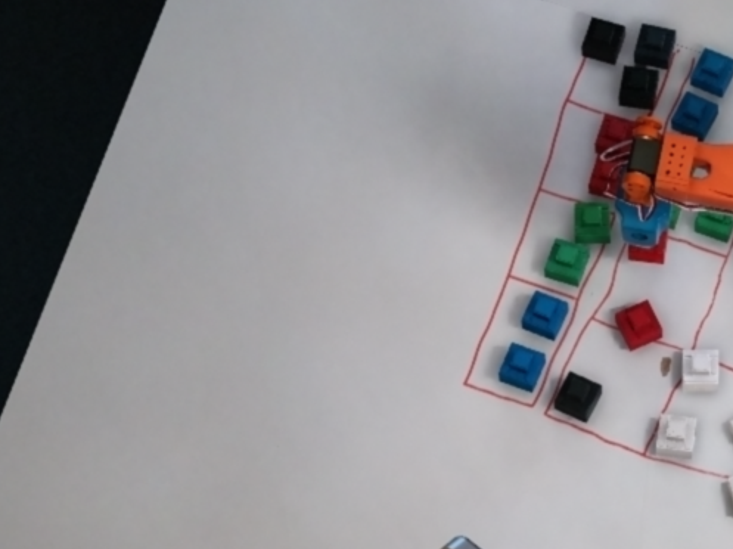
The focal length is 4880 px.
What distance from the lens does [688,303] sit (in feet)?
14.280

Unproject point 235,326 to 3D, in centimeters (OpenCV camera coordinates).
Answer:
(-11.7, 4.7, 437.0)

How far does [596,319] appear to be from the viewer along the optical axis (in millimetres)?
4352

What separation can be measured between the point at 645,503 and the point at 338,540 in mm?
271

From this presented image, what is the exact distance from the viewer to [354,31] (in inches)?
176.25

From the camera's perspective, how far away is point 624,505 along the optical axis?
168.57 inches

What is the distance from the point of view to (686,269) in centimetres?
436.5

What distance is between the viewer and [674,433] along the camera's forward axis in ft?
14.015

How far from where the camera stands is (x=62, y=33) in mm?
5330

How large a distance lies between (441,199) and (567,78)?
0.539 feet

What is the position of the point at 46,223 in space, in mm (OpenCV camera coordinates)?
(-343, -54, 5243)

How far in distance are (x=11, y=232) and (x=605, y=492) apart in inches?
45.14

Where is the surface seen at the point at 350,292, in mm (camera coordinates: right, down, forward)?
(-15, 17, 4376)

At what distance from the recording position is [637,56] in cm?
443.2

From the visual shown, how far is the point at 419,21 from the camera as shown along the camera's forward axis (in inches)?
176.25
